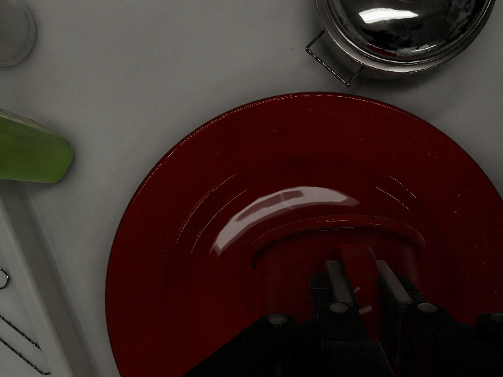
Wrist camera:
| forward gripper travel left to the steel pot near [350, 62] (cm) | 12 |
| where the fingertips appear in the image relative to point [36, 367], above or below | above |
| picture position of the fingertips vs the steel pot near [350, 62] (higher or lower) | lower |
